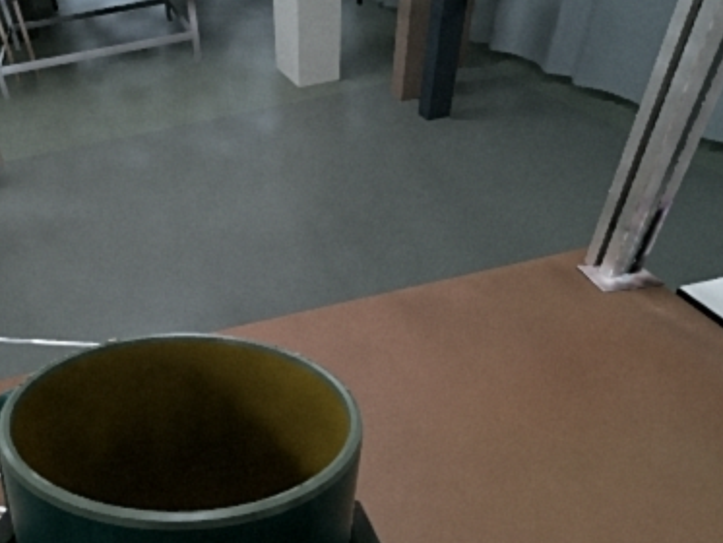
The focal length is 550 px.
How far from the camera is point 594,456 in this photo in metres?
0.502

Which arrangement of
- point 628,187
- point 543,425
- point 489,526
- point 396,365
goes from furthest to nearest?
point 628,187 → point 396,365 → point 543,425 → point 489,526

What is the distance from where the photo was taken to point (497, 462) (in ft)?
1.599

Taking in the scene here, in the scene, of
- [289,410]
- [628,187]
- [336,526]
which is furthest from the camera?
[628,187]

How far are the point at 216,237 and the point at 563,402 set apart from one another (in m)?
1.707

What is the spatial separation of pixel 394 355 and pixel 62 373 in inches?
18.70

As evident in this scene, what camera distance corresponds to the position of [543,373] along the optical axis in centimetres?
57.7

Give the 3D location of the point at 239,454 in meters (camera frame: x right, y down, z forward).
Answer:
(-0.037, 0.056, 0.158)

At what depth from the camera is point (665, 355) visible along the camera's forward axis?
0.608 meters

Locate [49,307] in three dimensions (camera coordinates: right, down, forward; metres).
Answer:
(-1.075, 0.122, 1.681)

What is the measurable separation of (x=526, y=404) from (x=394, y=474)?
0.147m

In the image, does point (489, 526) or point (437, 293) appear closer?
point (489, 526)

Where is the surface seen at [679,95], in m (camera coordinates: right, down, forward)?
(0.261, -0.147, 0.584)

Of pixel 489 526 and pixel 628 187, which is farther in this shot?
pixel 628 187

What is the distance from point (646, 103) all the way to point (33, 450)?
63.0cm

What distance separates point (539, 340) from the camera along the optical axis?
61.5 cm

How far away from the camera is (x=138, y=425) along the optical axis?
14.7cm

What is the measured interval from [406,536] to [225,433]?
31.7cm

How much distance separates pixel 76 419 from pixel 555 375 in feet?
1.689

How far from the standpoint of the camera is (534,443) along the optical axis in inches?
19.98

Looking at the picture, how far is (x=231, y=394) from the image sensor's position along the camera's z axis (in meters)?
0.153

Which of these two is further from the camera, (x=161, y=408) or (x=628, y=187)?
(x=628, y=187)

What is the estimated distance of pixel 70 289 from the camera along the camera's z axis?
1.764 metres
